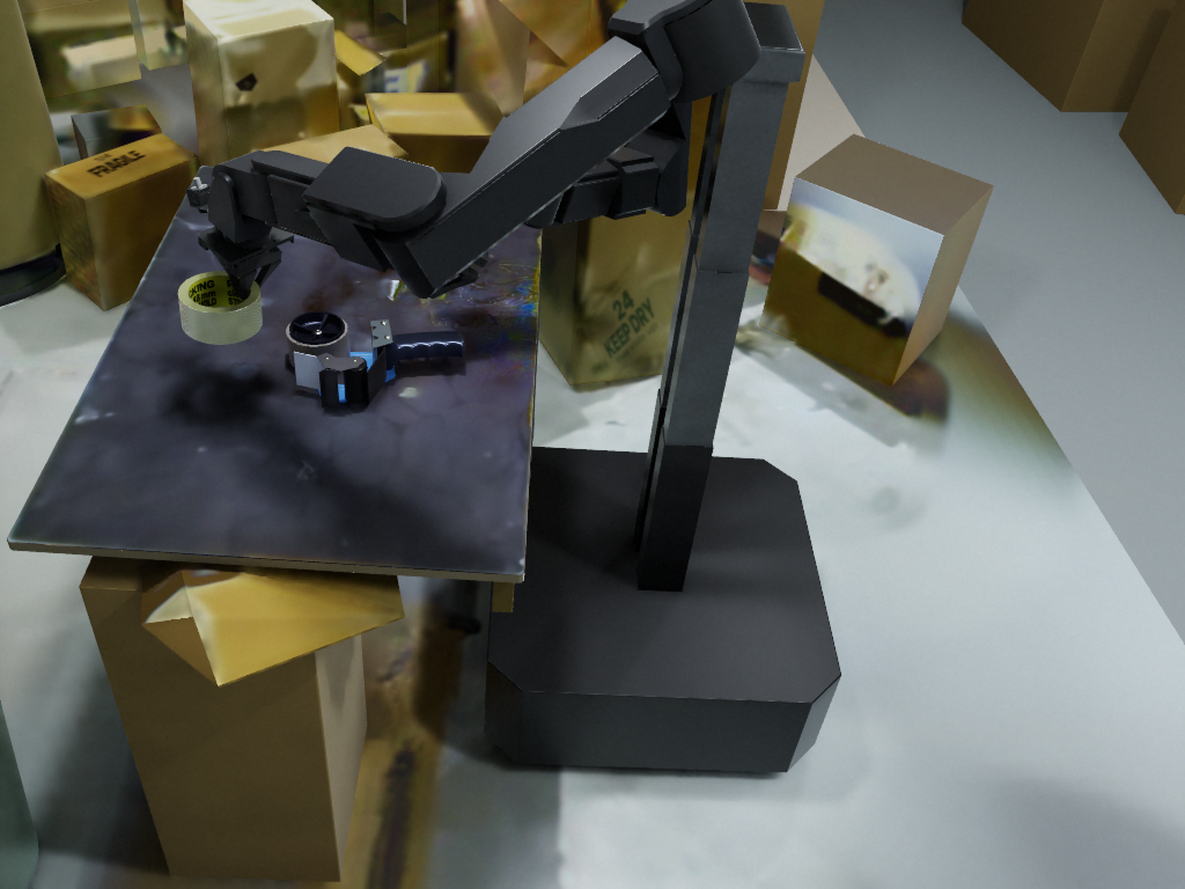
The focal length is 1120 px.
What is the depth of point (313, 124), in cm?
276.7
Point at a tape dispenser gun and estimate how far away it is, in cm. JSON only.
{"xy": [323, 377], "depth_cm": 148.0}
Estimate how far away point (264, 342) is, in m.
1.613
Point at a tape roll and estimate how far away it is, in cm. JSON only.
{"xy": [206, 300], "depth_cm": 146.4}
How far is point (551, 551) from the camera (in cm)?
206.3
